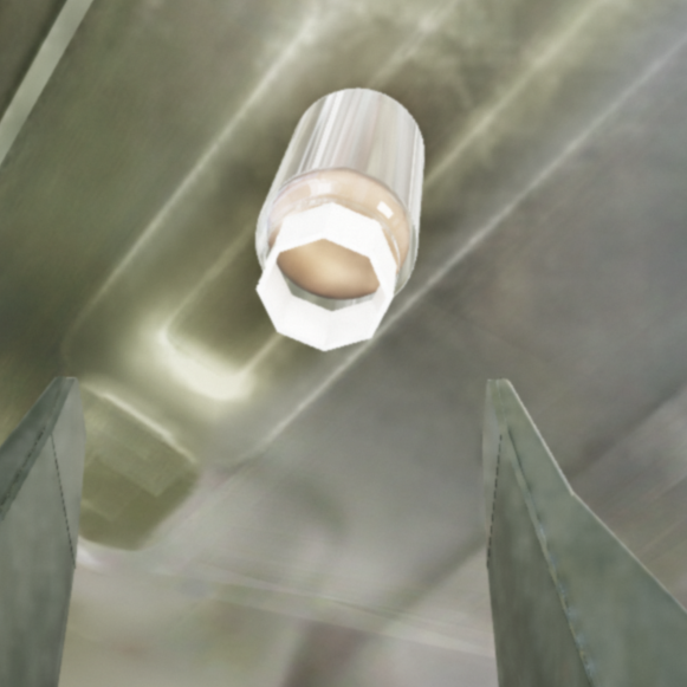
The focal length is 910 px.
Q: Tell me if the spot at (506, 577) is farther away than the spot at (363, 519). Write 1 for yes and 0 for no.
A: 0
Q: Estimate the distance between the camera and the spot at (542, 656).
A: around 10.5 cm
Q: Of the spot at (395, 349) and the spot at (503, 140), which has the smaller depth?
A: the spot at (503, 140)
Q: Depth reading at the spot at (279, 650)?
A: around 41.8 cm
Q: Distance from camera to the spot at (650, 235): does it exceed 10 cm? Write 1 for yes and 0 for no.
A: 1
